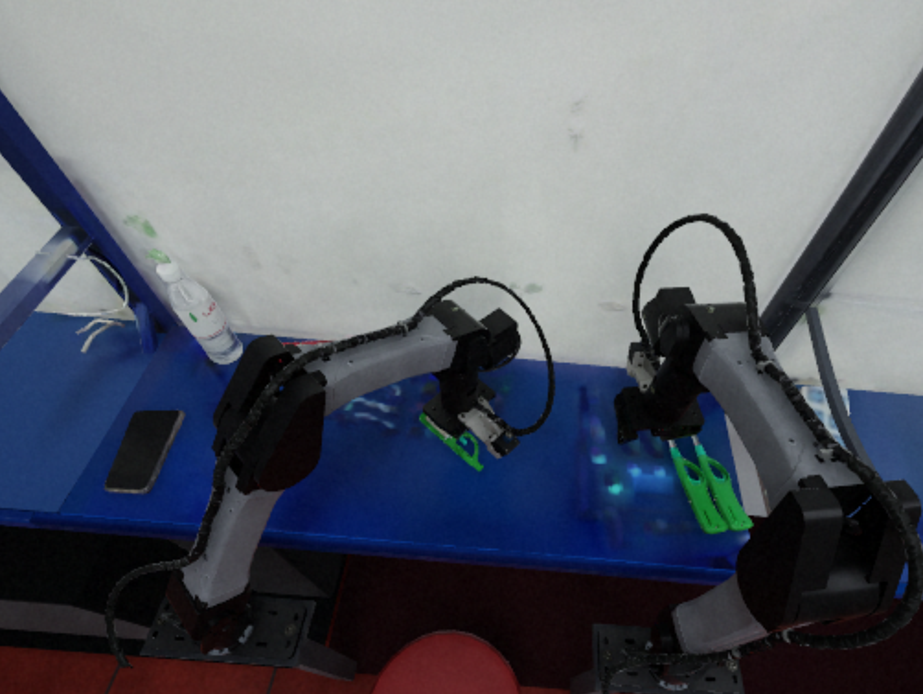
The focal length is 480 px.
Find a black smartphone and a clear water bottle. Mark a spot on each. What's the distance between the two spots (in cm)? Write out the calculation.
Black smartphone: pixel (151, 446), depth ≈ 80.9 cm
Clear water bottle: pixel (205, 319), depth ≈ 82.7 cm
Gap in the image plane ≈ 22.9 cm
Depth gap = 82.7 - 80.9 = 1.8 cm
Straight-line distance = √(gap in the image plane² + depth gap²) = √(22.9² + 1.8²) = 23.0 cm
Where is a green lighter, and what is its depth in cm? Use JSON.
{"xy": [732, 507], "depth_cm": 81.0}
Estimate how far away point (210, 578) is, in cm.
53.6
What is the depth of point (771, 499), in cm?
38.9
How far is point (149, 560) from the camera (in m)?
1.040
